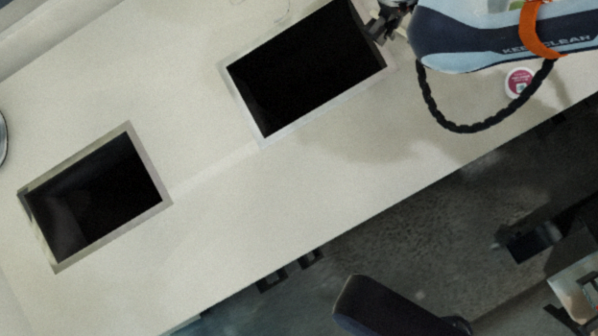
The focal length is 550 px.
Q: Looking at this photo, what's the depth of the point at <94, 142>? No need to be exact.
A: Around 108 cm
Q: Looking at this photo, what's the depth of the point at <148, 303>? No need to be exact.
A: Around 104 cm
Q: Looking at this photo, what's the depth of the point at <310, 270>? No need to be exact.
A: Around 184 cm
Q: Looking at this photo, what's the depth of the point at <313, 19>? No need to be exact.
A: Around 104 cm
